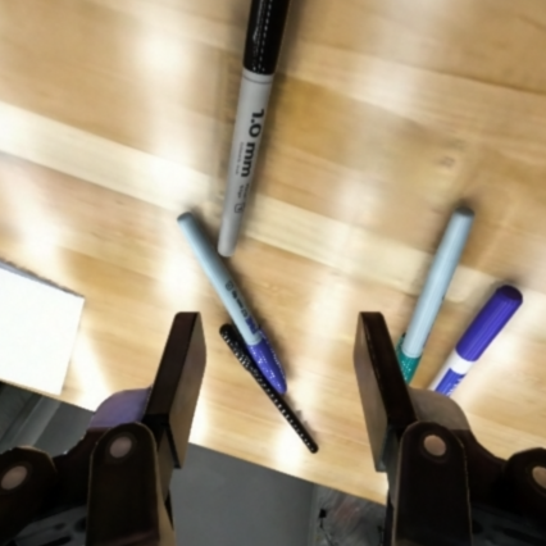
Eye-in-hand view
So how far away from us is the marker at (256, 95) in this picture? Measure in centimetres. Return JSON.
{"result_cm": 13.0}
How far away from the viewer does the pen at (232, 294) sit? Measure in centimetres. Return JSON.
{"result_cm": 20.7}
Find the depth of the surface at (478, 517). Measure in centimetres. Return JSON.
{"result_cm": 7.8}
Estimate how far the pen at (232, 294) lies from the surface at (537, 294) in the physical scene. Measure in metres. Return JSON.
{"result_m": 0.146}
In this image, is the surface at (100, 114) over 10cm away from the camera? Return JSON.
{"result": true}
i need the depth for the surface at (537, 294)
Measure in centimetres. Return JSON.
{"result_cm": 17.9}
